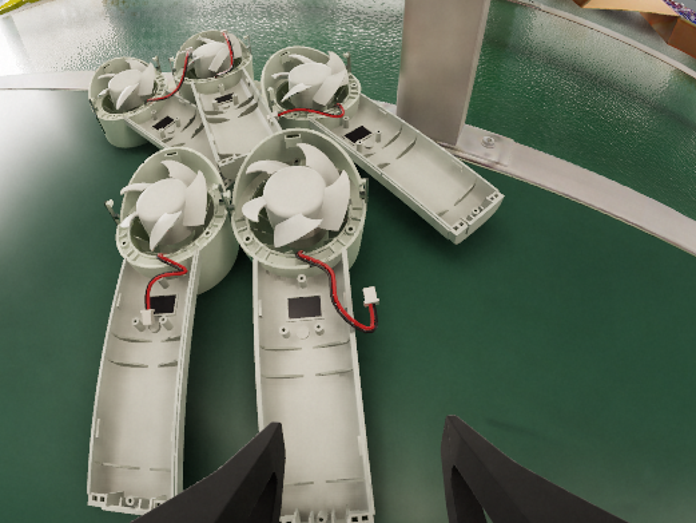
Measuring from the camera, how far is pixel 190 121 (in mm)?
270

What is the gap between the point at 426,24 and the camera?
0.205 m

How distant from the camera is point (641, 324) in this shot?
0.620ft

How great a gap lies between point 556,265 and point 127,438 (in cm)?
23.9

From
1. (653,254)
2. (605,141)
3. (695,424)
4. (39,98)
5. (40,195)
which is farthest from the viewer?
(39,98)

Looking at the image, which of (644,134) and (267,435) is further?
(644,134)

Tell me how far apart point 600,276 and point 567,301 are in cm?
3.5

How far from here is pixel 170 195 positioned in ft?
0.600

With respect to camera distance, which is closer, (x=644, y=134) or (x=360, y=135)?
(x=360, y=135)

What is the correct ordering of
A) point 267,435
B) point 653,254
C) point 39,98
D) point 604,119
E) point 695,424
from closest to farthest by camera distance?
point 267,435 < point 695,424 < point 653,254 < point 604,119 < point 39,98

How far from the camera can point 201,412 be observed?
17.0 cm

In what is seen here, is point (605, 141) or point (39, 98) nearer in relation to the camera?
point (605, 141)

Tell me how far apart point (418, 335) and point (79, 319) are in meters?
0.195

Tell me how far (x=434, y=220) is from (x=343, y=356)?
0.080 meters

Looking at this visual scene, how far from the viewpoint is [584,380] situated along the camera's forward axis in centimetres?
17.3

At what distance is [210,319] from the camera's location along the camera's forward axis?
19.9 centimetres

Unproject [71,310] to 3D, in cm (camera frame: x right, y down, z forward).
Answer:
(-16.9, 2.6, 20.3)

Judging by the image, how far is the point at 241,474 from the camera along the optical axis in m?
0.072

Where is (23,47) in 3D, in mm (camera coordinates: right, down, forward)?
(-666, -455, 556)

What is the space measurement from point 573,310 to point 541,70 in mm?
292

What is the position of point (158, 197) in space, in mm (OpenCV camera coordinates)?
(-94, -33, 183)

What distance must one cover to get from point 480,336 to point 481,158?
5.27 inches

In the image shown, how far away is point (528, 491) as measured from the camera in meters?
0.058
